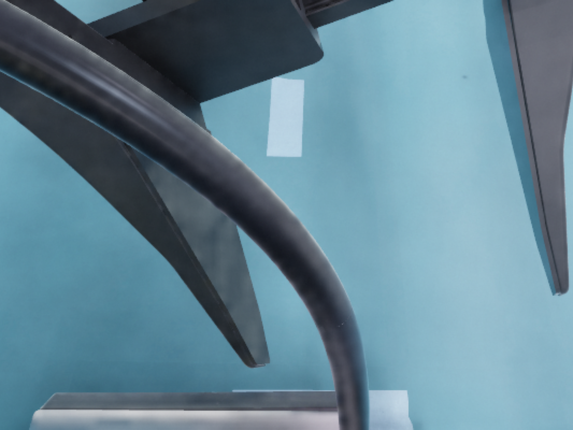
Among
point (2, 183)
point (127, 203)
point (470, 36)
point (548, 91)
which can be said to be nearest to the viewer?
point (548, 91)

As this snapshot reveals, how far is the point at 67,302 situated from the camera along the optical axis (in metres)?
0.299

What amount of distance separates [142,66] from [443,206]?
0.194 metres

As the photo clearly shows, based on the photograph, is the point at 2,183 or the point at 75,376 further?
the point at 2,183

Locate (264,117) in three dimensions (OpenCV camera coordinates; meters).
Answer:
(-0.011, -0.052, 0.367)

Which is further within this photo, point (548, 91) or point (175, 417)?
point (175, 417)

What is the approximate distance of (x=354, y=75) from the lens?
38.6 centimetres

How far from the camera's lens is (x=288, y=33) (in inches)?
6.99

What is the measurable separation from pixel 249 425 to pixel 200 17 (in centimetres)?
11.9

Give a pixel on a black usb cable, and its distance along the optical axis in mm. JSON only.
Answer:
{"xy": [209, 173], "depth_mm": 45}

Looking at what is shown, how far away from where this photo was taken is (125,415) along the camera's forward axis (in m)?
0.210

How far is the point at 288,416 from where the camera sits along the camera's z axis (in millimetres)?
208

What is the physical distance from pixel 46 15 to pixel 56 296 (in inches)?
7.56

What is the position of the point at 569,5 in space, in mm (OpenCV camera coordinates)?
(51, -38, 124)

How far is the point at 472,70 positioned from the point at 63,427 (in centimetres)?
28.8

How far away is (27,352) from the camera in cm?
28.5

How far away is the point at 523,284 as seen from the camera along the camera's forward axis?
0.985 ft

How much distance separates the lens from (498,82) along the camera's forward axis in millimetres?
176
